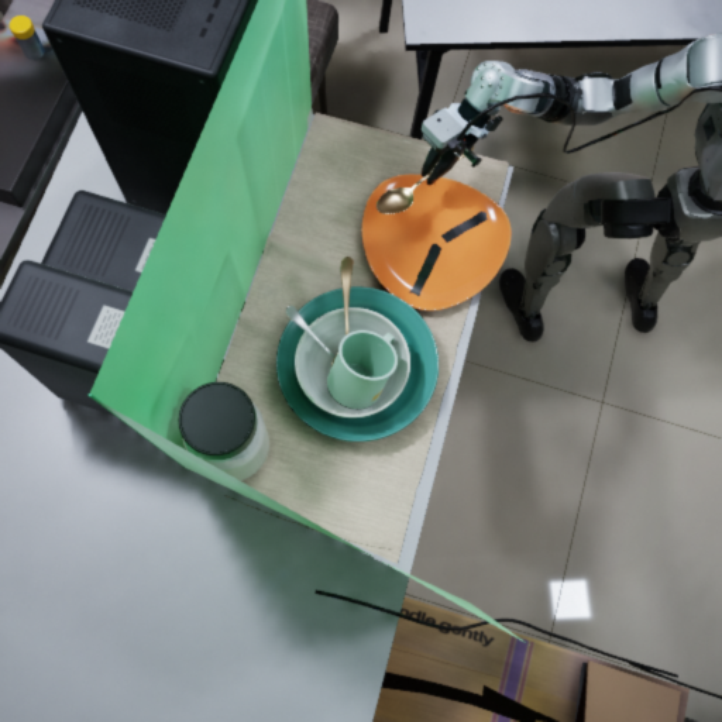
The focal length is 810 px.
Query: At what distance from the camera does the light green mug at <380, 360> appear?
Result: 1.20 m from the camera.
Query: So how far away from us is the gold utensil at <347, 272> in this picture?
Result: That's 1.20 m.
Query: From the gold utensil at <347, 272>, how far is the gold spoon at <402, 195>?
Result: 0.18 m or so.
